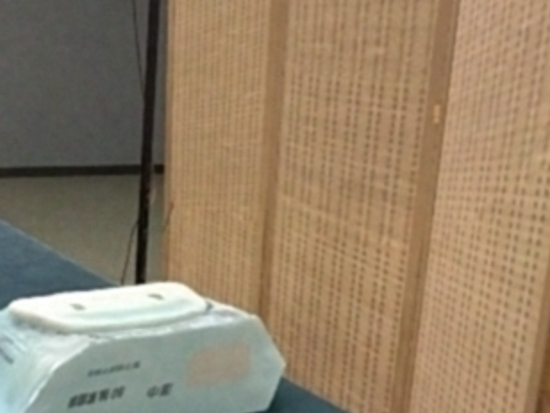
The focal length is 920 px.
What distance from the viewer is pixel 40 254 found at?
0.946 metres

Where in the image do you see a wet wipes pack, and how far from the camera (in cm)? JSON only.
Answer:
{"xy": [79, 376], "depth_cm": 47.7}

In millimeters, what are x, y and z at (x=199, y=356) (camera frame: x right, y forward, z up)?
(-44, 526, -87)

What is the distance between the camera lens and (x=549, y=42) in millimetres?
858

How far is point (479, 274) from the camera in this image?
1.005m

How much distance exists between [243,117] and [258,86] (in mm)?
79

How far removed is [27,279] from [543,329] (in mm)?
458

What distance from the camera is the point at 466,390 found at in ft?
3.312

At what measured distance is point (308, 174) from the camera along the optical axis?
5.258ft

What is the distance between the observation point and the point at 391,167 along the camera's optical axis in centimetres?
136.6

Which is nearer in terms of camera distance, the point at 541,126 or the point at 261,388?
the point at 261,388

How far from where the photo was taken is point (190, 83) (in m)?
2.039

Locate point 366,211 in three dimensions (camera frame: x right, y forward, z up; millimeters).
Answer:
(137, 1428, -10)

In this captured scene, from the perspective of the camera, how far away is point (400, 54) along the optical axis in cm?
135.0

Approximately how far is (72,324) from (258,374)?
129mm

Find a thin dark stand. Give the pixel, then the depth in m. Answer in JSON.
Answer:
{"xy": [152, 38], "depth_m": 1.818}

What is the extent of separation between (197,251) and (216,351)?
4.950ft
